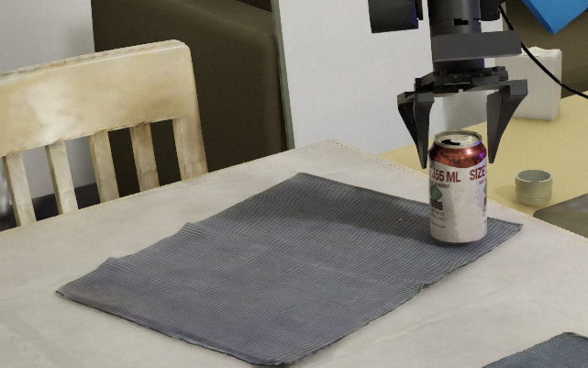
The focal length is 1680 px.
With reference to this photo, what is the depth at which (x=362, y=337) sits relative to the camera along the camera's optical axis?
170.1cm

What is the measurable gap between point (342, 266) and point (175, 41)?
52.8 cm

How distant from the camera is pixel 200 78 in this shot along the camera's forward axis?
3392mm

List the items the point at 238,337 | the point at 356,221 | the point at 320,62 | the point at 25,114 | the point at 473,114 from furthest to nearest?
1. the point at 473,114
2. the point at 320,62
3. the point at 25,114
4. the point at 356,221
5. the point at 238,337

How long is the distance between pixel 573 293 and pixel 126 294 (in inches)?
18.84

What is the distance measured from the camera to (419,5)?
1843mm

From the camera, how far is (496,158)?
305.5 cm

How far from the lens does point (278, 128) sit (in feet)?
10.634

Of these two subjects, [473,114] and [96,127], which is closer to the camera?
[96,127]

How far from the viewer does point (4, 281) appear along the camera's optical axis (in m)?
1.861

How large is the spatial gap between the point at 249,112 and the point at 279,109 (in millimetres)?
77

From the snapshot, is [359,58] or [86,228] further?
[359,58]

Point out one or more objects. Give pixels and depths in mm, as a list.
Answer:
- chair [110,87]: 2206 mm
- placemat [312,274]: 1844 mm
- cup [528,193]: 2815 mm

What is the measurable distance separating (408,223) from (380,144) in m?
1.401

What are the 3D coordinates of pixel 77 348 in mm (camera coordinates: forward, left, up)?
(1698, 219, -166)

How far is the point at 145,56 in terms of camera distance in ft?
7.310

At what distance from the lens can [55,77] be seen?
216.5 centimetres

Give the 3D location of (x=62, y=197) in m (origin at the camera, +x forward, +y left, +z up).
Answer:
(2.181, 0.300, -0.018)
